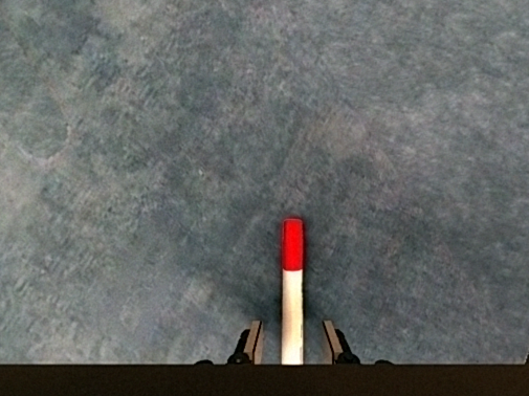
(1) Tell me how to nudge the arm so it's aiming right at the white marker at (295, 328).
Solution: 0.3 cm right / 0.4 cm up
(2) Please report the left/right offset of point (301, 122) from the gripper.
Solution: 0.9 cm right
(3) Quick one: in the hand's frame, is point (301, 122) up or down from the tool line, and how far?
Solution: 16.8 cm up
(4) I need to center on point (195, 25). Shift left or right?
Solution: left
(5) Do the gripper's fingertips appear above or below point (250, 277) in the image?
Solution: below
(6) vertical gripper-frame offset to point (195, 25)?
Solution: 26.1 cm up
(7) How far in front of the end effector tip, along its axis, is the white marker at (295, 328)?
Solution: about 0.5 cm
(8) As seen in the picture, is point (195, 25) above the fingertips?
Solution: yes
